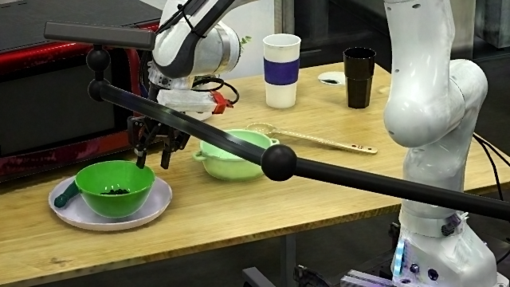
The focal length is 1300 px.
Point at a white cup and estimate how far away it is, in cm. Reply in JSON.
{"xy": [288, 66], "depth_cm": 302.4}
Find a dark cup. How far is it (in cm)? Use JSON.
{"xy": [357, 96], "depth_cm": 305.9}
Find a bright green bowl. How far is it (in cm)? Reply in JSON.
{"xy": [142, 183], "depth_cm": 262.2}
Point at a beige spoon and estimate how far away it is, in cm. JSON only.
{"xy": [270, 129], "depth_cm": 292.5}
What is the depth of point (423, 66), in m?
2.188
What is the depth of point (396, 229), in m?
2.618
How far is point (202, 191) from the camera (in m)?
2.679
